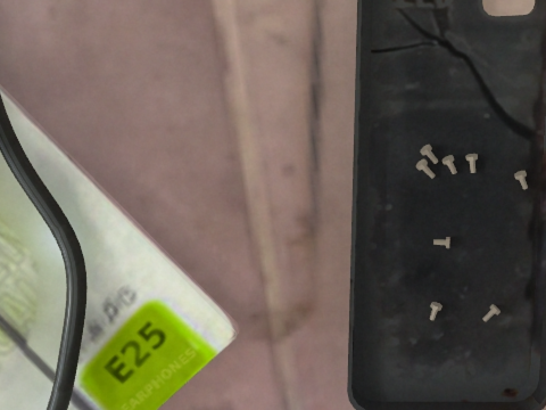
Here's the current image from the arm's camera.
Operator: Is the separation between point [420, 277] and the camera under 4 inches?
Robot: No.
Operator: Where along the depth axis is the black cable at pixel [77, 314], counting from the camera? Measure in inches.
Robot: ~7.5 inches.
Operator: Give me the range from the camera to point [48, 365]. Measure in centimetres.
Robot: ~19.9 centimetres.
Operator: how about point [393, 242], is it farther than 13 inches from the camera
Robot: No.
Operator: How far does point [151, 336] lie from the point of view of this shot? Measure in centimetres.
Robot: ~19.8 centimetres.
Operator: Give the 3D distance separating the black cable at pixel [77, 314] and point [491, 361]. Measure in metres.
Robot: ~0.099 metres.
